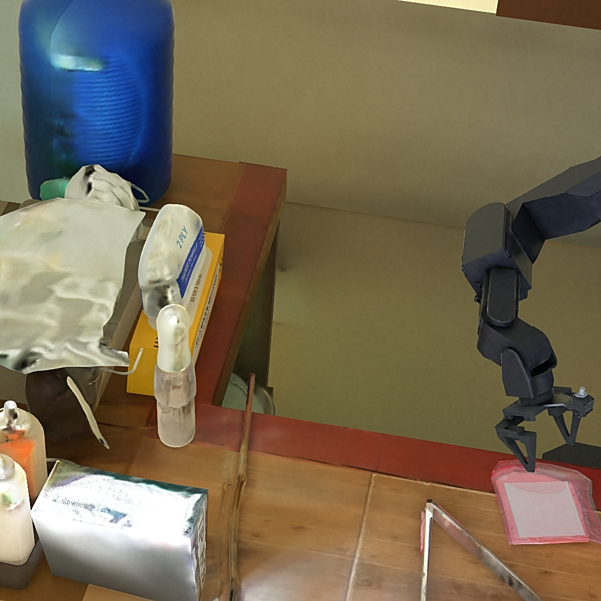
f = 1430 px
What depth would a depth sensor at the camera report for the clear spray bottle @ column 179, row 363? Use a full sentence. From the viewpoint of this photo, the clear spray bottle @ column 179, row 363 is 2.34 m away.
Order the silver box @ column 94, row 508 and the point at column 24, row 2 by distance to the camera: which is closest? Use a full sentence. Depth-wise, of the silver box @ column 94, row 508 and the point at column 24, row 2, the nearer is the silver box @ column 94, row 508.
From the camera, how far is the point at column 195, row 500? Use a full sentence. The point at column 195, row 500 has a depth from the camera of 2.13 m.
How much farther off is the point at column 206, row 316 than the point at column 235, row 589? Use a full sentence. The front-to-back separation from the point at column 235, row 589 back to the point at column 206, row 316 is 0.48 m.
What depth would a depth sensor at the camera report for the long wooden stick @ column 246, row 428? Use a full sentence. From the viewpoint of this photo, the long wooden stick @ column 246, row 428 is 2.49 m away.
